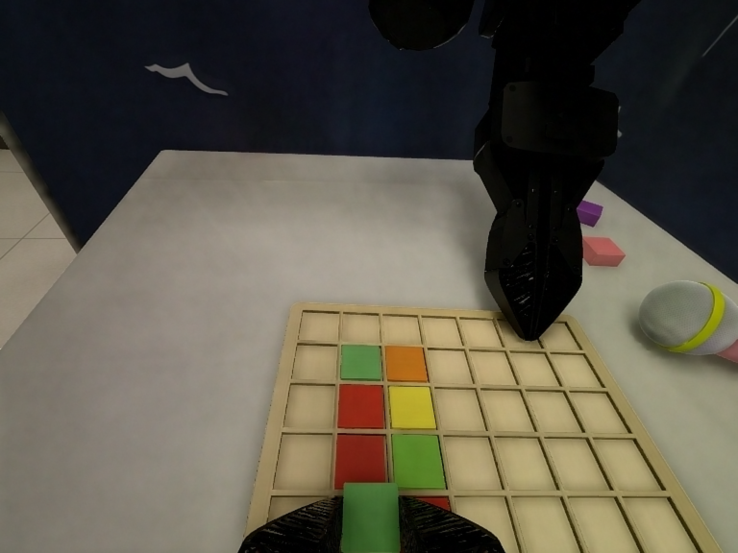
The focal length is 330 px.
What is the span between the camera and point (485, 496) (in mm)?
165

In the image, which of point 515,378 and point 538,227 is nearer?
point 515,378

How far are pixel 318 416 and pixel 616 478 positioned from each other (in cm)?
16.3

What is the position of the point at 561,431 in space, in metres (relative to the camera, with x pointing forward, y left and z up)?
(0.194, -0.112, -0.090)

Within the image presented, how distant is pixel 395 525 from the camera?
14.5 cm

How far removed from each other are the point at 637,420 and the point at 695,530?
53 millimetres

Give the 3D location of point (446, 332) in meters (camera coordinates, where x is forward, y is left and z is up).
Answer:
(0.242, -0.056, -0.041)

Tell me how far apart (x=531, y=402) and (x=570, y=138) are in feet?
0.56

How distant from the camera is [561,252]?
0.23m

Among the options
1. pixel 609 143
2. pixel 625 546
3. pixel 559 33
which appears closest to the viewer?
pixel 625 546

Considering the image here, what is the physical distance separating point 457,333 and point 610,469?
11.0 cm

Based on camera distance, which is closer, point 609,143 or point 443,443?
point 443,443

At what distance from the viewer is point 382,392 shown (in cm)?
20.3

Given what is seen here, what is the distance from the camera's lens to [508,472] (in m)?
0.17

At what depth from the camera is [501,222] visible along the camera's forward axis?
9.44 inches

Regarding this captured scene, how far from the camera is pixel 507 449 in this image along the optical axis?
0.18m

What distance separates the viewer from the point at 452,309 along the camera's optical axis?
25.6cm

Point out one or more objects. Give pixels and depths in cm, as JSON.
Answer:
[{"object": "pink toy microphone", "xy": [673, 322], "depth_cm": 22.8}, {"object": "pink block", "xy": [600, 252], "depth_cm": 31.8}]
